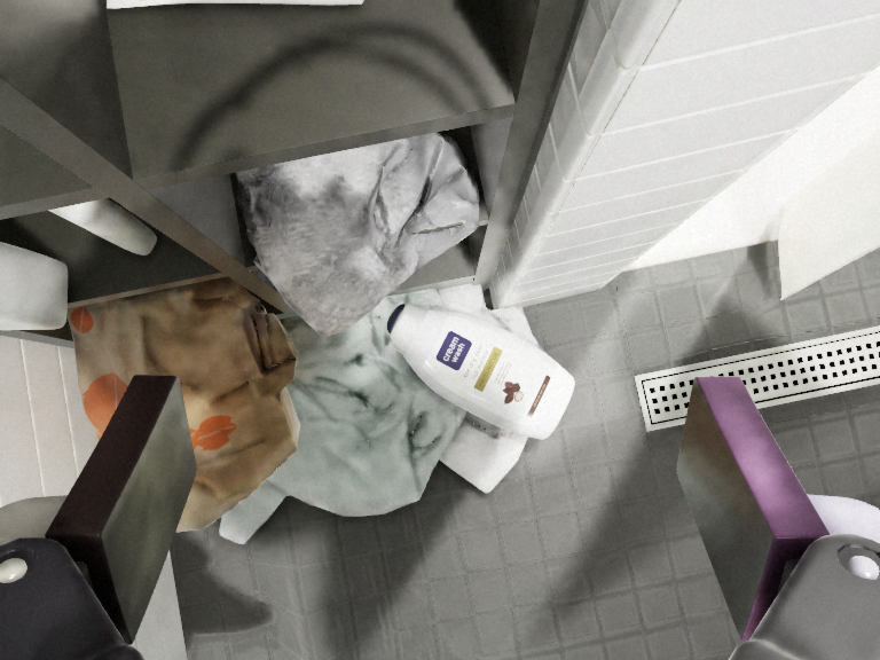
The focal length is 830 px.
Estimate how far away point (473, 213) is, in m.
0.651
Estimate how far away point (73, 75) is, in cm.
35.6
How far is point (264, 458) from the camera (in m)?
0.766
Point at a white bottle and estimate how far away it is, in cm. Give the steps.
Pixel: (472, 362)
Edge pixels: (387, 321), (564, 409)
Size in the image = sqrt((564 - 387)**2 + (409 - 321)**2) = 198 px
True size ~ 22.9 cm
Depth = focal length * true size / size in the image = 830 * 22.9 / 198 = 96.0 cm
